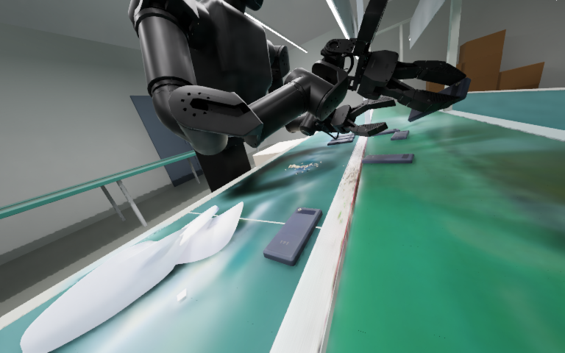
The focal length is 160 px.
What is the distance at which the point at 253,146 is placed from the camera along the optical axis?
35.3cm

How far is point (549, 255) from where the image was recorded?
14.7cm

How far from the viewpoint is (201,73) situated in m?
0.50

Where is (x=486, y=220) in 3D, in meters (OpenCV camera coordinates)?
(0.245, 0.053, 0.197)

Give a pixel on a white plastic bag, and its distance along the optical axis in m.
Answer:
(145, 260), 0.211 m

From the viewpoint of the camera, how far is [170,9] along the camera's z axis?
315 mm

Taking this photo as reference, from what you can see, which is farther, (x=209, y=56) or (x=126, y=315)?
(x=209, y=56)

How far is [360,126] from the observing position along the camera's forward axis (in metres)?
0.51

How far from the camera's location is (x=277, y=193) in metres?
0.41

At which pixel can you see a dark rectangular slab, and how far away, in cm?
[454, 89], 33.2 cm

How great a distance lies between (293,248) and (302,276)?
0.03m

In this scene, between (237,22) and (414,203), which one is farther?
(237,22)

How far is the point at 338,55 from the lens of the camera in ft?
1.18

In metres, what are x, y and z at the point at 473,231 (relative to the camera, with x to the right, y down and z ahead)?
(0.218, 0.063, 0.188)

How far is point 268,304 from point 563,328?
208mm

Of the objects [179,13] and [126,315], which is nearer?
[126,315]

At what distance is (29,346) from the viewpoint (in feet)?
0.54

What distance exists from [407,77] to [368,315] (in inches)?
17.99

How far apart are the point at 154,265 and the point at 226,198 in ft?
0.84
